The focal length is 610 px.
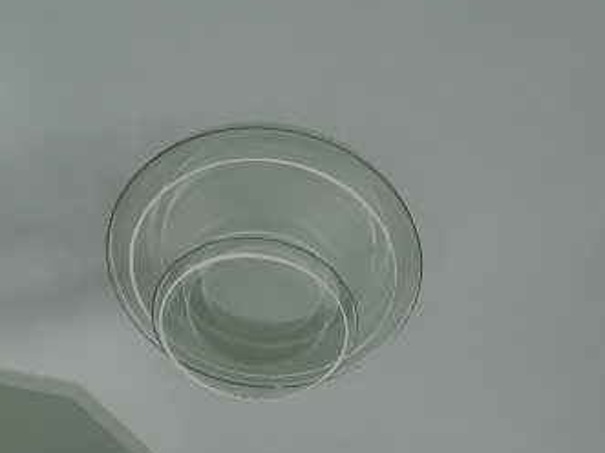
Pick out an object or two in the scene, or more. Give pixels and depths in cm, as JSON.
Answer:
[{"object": "clear jar lid", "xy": [242, 267], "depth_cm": 15.6}]

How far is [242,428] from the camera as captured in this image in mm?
256

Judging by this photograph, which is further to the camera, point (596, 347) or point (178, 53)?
point (596, 347)

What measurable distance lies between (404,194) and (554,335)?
0.08 metres

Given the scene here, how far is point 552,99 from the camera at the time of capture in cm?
17.7

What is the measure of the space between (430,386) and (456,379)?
0.01 m

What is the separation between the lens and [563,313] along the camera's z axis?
0.22 metres

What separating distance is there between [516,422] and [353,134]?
0.14 metres

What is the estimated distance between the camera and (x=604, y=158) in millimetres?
186

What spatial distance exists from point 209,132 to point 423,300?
3.94 inches

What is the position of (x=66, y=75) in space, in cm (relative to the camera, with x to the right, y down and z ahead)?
(-6.9, -4.4, 18.3)

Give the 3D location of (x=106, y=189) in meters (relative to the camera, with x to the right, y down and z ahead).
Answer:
(-0.063, -0.012, 0.202)

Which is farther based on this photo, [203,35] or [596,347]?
[596,347]

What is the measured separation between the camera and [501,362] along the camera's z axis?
0.23 meters

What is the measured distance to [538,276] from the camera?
0.688ft

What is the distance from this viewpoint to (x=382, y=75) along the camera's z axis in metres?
0.18

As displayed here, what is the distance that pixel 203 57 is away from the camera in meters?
0.18
